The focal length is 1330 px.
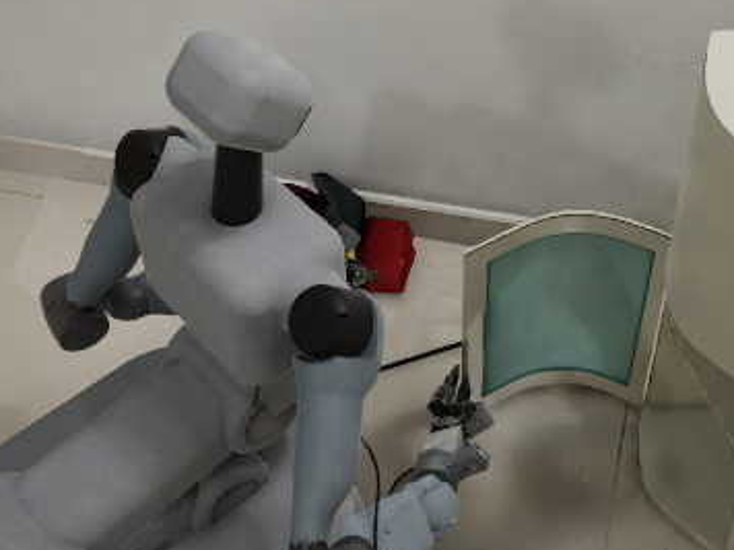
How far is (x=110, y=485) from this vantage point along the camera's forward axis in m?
2.00

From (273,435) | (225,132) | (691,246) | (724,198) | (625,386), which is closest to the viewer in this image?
(225,132)

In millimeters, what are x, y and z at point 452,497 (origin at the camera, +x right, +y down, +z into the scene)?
(134, 346, 2091)

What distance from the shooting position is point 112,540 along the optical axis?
6.620ft

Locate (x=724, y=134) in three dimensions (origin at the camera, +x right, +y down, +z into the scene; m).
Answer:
(0.466, -0.183, 1.715)

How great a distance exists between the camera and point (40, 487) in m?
2.01

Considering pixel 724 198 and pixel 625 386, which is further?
pixel 625 386

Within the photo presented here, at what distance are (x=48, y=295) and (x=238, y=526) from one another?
48.7cm

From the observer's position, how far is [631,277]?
2.30m

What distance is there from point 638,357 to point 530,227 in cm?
40.1

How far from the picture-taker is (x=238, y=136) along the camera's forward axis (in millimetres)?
1666

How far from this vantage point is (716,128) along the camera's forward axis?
1.73m

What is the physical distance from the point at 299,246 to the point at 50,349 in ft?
3.52

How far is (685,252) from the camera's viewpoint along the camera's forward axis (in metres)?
1.95

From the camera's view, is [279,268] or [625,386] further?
[625,386]

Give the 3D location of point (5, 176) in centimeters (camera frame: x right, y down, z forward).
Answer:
(-81.9, -22.5, 303.6)

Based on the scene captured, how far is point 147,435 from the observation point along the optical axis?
203.2 centimetres

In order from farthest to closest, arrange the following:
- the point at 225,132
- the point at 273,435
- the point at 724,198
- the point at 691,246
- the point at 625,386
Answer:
the point at 625,386 > the point at 273,435 > the point at 691,246 > the point at 724,198 > the point at 225,132

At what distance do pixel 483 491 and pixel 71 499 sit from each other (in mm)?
814

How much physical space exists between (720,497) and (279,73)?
1.23 m

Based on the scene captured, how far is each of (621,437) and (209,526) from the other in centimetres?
82.9

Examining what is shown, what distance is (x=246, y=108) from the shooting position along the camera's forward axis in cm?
164.6

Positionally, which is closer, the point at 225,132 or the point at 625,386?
the point at 225,132
